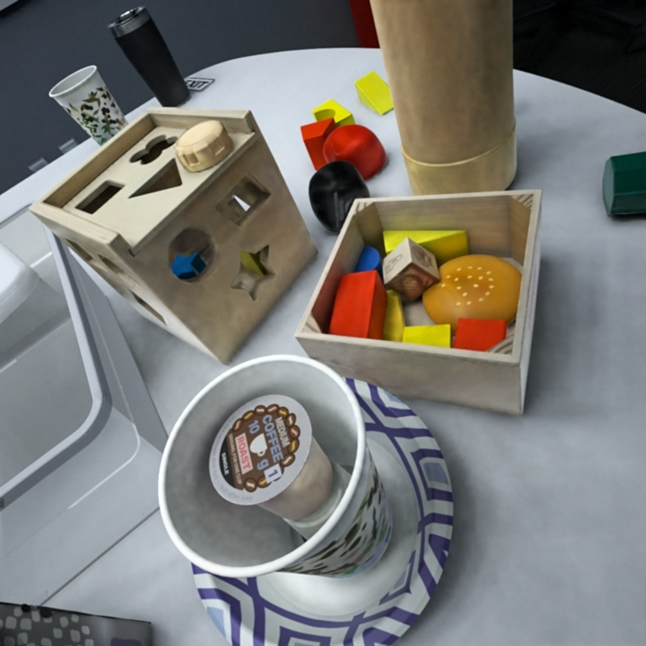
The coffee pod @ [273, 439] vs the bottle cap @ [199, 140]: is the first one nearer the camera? Yes
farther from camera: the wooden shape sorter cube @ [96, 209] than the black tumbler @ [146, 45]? No
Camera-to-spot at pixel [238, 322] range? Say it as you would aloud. Fourteen inches
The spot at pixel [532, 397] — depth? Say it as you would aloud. Ten inches
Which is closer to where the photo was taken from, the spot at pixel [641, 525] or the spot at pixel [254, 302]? The spot at pixel [641, 525]
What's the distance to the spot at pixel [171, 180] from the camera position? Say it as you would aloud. Sixteen inches
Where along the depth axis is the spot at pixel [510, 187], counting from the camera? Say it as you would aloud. Fifteen inches
